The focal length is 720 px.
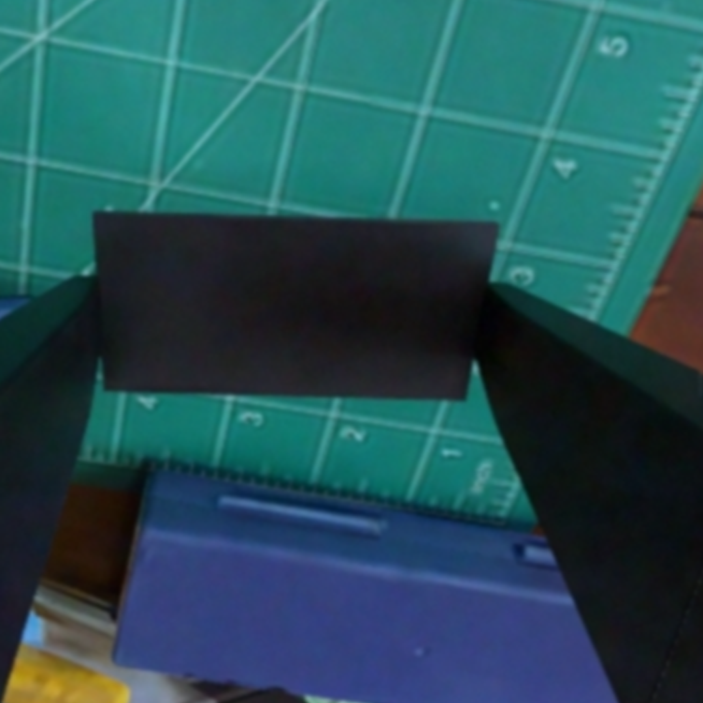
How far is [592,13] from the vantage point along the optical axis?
13.4 cm

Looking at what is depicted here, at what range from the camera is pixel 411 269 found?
0.354 feet

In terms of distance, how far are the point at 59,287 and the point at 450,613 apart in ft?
0.44

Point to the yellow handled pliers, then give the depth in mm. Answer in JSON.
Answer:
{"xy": [39, 673], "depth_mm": 204}

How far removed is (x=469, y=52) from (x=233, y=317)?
71 mm

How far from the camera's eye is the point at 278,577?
17.9cm

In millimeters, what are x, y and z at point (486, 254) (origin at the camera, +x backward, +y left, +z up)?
(-108, -19, 15)

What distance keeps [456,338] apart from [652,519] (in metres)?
0.04

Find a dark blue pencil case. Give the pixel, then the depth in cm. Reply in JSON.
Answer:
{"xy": [259, 605], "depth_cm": 18.4}

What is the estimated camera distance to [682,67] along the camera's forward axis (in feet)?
0.47

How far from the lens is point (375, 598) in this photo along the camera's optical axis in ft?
0.61

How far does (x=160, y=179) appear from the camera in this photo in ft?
0.46

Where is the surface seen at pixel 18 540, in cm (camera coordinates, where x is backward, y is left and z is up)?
(-7.7, 3.6, -2.0)

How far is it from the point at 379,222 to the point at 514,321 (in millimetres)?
22

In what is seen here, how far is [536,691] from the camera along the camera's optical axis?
212 millimetres

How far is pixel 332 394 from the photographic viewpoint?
119 mm
